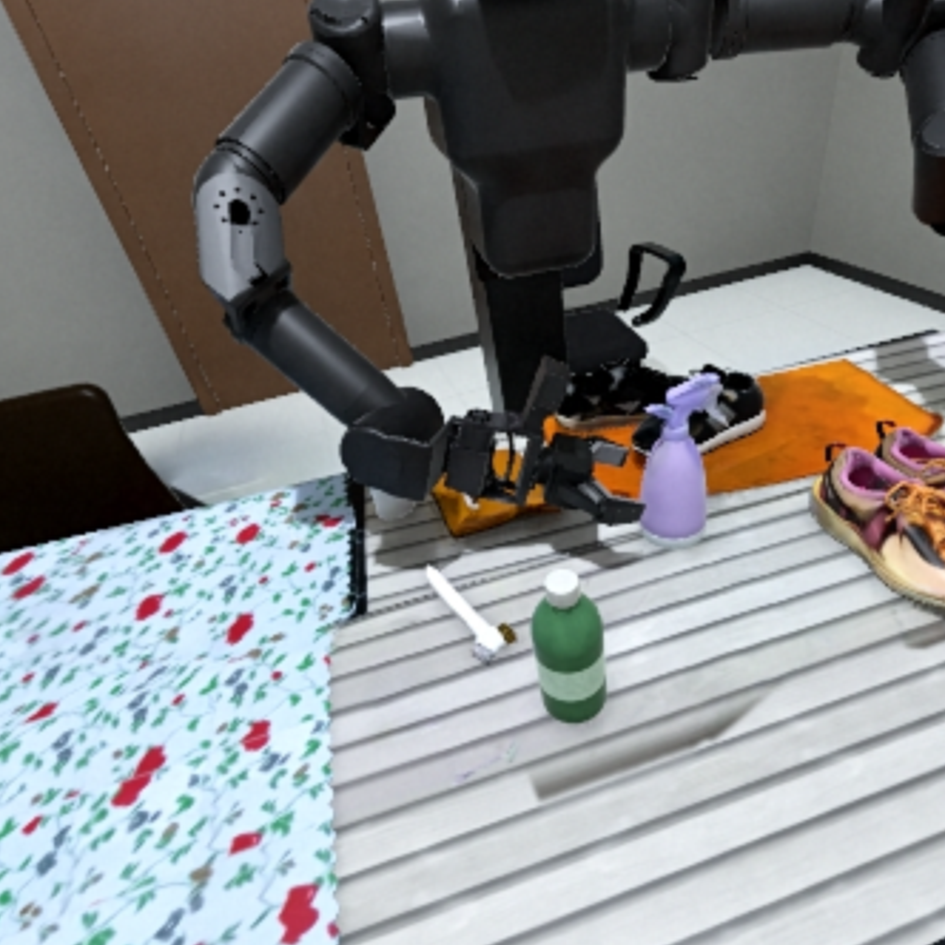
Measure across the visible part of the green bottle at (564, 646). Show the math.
Real size ≈ 6.0 cm
Opposite edges: (532, 649), (603, 643)
Apparent size = √((603 - 532)² + (649 - 643)²) = 71 px
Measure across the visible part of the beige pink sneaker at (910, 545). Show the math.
Real size ≈ 11.7 cm
Opposite edges: (888, 588), (939, 490)
Apparent size = √((939 - 888)² + (588 - 490)²) = 110 px
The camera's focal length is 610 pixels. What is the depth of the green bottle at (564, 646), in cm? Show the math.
Distance = focal length × real size / apparent size = 610 × 6.0 / 71 = 51.5 cm
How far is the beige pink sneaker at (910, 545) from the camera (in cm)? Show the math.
Distance = focal length × real size / apparent size = 610 × 11.7 / 110 = 64.9 cm
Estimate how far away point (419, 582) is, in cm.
75.2
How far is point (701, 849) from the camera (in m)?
0.483
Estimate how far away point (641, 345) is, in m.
2.020
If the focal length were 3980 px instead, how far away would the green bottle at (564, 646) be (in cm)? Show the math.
Distance = focal length × real size / apparent size = 3980 × 6.0 / 71 = 336.3 cm
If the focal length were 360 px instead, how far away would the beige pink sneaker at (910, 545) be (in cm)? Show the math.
Distance = focal length × real size / apparent size = 360 × 11.7 / 110 = 38.3 cm
